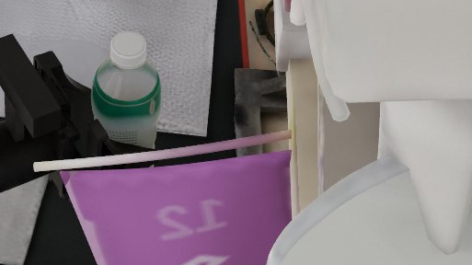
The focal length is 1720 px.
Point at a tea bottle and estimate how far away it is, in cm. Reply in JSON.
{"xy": [135, 91], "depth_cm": 147.1}
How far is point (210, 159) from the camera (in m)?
1.662
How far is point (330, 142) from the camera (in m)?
1.013
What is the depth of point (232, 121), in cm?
169.3
